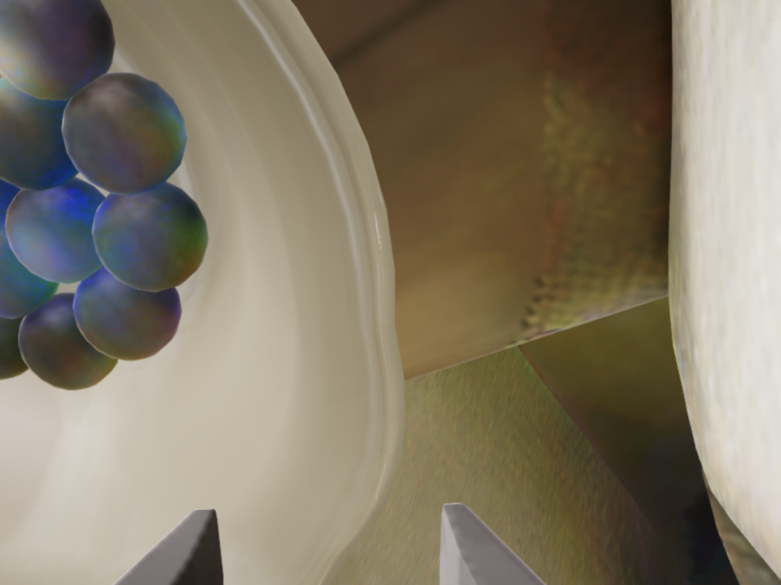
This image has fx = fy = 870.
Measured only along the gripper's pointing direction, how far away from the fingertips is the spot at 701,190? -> 4.2 centimetres from the fingertips.
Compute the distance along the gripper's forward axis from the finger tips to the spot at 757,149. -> 2.1 centimetres in the pointing direction.
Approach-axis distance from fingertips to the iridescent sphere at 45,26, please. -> Something like 7.0 centimetres.
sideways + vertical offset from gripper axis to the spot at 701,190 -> The alignment correction needed for the spot at 701,190 in gripper coordinates is 5.9 centimetres to the right and 3.5 centimetres up.
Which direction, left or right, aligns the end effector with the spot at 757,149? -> I'd say right.
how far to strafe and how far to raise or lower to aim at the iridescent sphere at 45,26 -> Approximately 5.0 centimetres to the left and 5.6 centimetres up.
